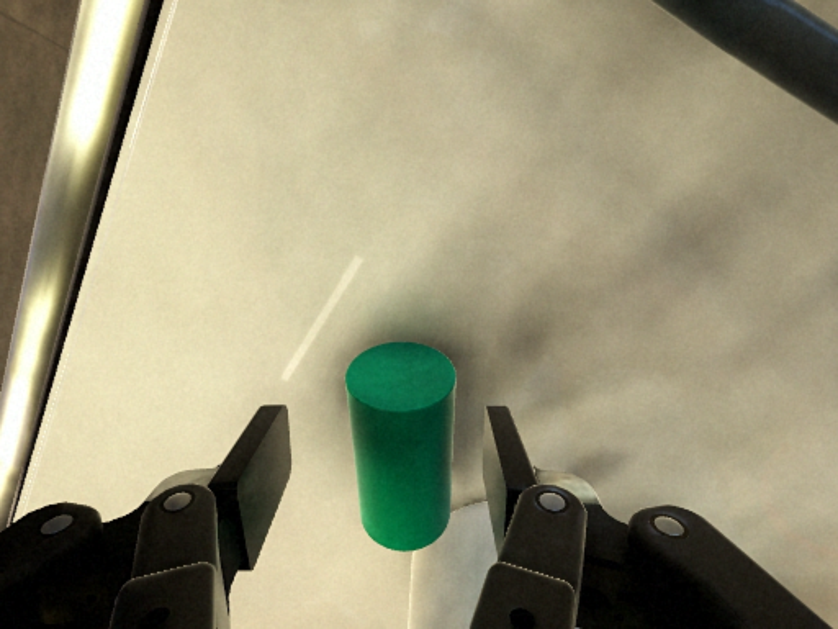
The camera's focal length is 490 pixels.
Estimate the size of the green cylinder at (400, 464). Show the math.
Real span ≈ 6.6 cm
Edge pixels: (400, 342), (400, 552)
Span in pixels = 552 − 342 = 210 px
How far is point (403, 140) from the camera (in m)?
0.116
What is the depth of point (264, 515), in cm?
11.3
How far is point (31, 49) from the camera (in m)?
0.877
